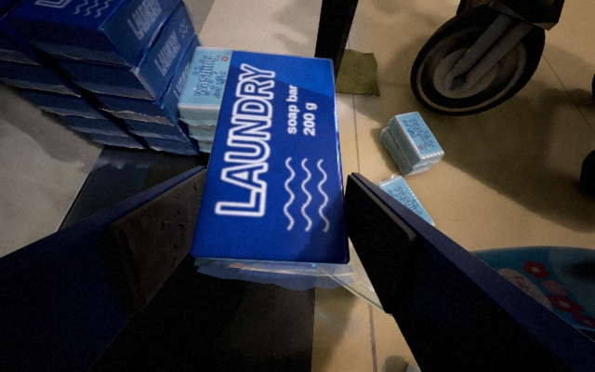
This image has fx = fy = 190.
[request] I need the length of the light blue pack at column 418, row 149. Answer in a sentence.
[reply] The longest side of the light blue pack at column 418, row 149 is approximately 4.0 in.
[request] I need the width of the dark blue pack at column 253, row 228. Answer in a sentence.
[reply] The span of the dark blue pack at column 253, row 228 from edge to edge is 2.4 in.
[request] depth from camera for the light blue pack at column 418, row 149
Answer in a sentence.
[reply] The distance from the camera to the light blue pack at column 418, row 149 is 12.5 in.
